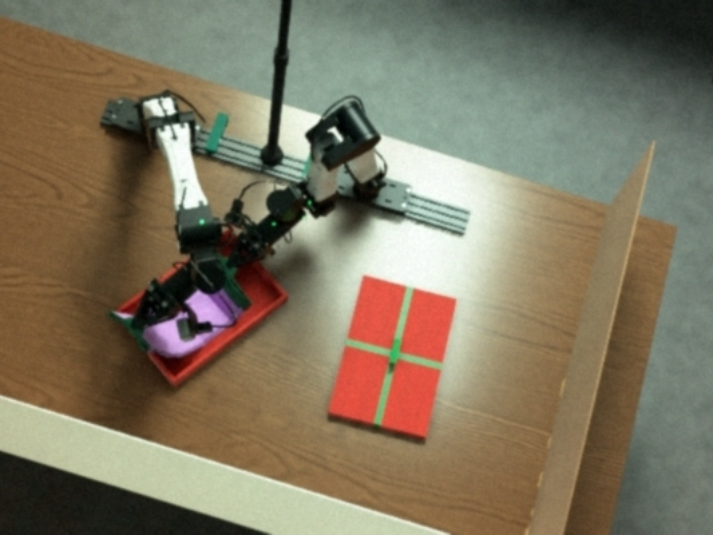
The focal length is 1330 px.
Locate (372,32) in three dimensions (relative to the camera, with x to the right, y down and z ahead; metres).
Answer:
(0.049, -0.716, 4.071)

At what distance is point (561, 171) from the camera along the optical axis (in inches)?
156.06

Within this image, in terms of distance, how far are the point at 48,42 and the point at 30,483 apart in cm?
115.7

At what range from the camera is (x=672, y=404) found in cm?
373.8

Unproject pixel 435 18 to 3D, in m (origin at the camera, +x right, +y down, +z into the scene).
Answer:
(0.243, -0.769, 4.111)

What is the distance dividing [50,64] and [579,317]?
1352 mm

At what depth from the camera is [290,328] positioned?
2.94 meters

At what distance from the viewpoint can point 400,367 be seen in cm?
290.5

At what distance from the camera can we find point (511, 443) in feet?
9.48

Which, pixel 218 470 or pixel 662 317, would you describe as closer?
pixel 218 470

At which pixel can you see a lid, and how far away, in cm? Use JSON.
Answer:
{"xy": [379, 371], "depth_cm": 289.8}

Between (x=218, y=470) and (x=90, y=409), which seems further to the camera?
(x=90, y=409)

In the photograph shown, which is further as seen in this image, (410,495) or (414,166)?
(414,166)

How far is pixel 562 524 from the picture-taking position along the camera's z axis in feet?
8.13

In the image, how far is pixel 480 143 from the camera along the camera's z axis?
3.97 m

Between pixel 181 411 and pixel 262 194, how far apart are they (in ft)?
1.76

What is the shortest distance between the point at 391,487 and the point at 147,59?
67.52 inches

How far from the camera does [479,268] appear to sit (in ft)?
9.93
